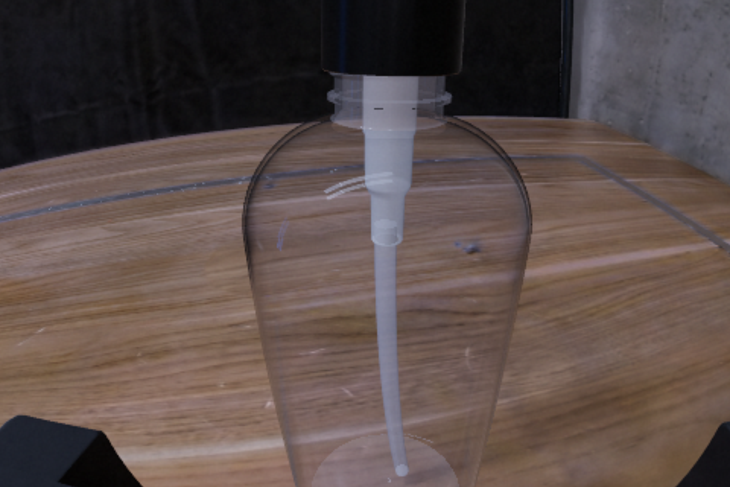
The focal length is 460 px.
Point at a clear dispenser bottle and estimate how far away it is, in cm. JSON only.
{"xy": [370, 346], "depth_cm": 8.8}
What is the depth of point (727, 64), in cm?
53.7
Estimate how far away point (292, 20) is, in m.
0.65
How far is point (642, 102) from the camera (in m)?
0.74
